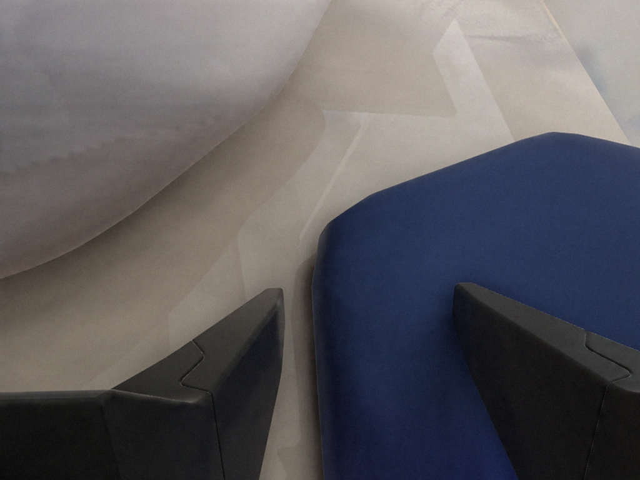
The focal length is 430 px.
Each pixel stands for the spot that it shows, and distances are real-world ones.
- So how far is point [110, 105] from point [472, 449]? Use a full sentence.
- The real-world distance between point [110, 105] and point [472, 449] is approximately 10.1 cm.
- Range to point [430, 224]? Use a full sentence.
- The depth of point [430, 224] is 12.2 cm.
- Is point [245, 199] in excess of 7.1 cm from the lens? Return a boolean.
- true
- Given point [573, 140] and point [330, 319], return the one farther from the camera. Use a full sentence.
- Of point [573, 140] and point [330, 319], the more distant from the viewpoint is point [573, 140].
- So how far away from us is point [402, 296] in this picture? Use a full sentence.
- The camera sees point [402, 296] at a depth of 11.1 cm.
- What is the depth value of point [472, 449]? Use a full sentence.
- Looking through the camera, point [472, 449] is about 9.8 cm away.
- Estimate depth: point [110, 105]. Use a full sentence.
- The photo places point [110, 105] at a depth of 6.6 cm.
